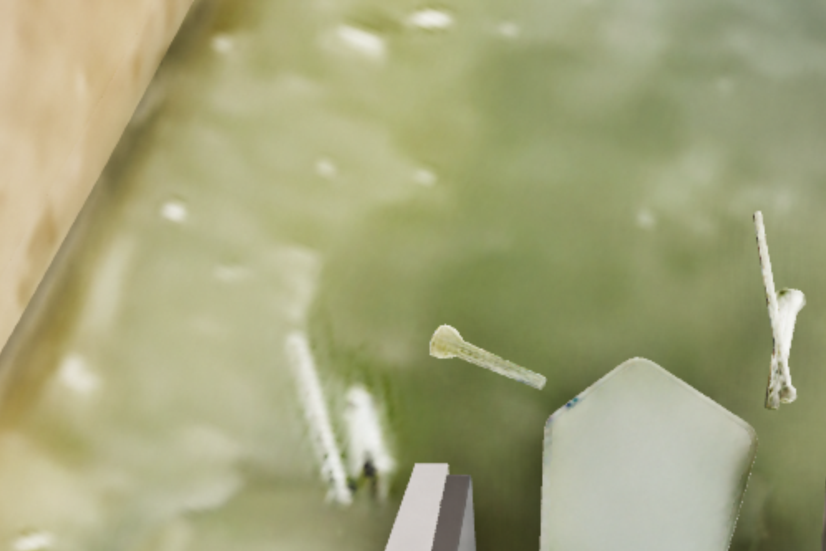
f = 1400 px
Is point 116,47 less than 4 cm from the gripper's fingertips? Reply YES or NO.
NO
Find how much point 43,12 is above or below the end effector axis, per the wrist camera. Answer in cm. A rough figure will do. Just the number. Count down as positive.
-6
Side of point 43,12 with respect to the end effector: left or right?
left
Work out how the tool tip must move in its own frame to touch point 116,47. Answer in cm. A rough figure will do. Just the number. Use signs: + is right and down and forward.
-7, -5, 4
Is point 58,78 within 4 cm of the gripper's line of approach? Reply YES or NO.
NO
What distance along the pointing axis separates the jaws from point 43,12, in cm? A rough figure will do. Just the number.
2
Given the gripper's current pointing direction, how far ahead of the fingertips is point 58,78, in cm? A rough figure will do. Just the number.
3
